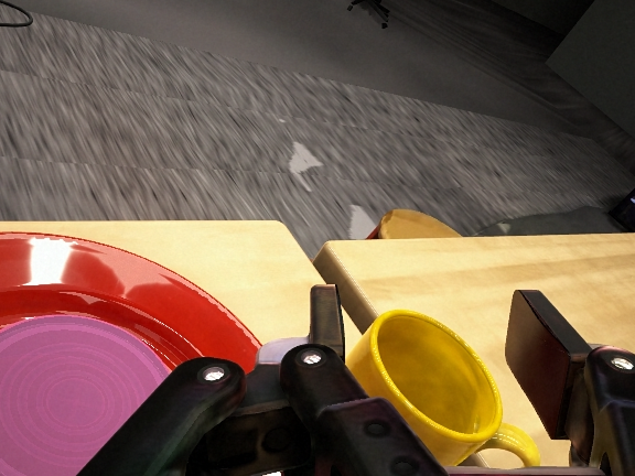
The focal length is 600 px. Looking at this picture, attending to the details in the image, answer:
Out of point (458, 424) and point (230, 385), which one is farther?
point (458, 424)

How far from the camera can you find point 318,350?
119 mm

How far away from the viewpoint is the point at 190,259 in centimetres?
45.3

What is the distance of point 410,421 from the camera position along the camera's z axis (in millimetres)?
298

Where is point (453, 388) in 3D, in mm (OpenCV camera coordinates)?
(84, 93, 370)

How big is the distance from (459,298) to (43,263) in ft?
1.334

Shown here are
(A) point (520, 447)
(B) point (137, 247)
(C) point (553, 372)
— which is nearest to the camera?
(C) point (553, 372)

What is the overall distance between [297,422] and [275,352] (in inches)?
0.78

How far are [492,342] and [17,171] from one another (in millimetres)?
1655

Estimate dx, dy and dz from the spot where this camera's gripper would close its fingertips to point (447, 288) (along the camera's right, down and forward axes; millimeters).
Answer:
(105, 30, 452)

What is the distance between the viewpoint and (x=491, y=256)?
73.3 centimetres

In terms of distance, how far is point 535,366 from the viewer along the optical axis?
0.475 ft

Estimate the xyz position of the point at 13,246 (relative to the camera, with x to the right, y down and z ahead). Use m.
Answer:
(-0.174, 0.005, 0.345)

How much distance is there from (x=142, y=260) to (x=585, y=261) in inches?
28.01

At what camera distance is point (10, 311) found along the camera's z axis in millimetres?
333

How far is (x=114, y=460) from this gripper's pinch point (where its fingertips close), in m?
0.099

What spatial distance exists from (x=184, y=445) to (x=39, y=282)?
28.7cm

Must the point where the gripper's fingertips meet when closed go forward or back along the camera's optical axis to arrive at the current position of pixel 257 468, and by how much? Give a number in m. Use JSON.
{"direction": "back", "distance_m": 0.053}

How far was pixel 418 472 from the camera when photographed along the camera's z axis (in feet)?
0.264

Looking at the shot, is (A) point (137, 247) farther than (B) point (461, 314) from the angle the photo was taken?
No

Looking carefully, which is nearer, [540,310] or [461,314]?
[540,310]

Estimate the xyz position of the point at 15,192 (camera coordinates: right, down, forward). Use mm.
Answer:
(-872, -132, 1747)

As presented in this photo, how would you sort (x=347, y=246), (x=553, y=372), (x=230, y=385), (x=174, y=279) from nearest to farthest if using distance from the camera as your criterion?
1. (x=230, y=385)
2. (x=553, y=372)
3. (x=174, y=279)
4. (x=347, y=246)

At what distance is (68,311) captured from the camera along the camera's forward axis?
353 millimetres

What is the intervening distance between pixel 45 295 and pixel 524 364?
0.284 meters

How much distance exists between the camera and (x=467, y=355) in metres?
0.363

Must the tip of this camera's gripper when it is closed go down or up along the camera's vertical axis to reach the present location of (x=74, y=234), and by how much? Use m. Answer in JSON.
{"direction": "up", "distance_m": 0.024}
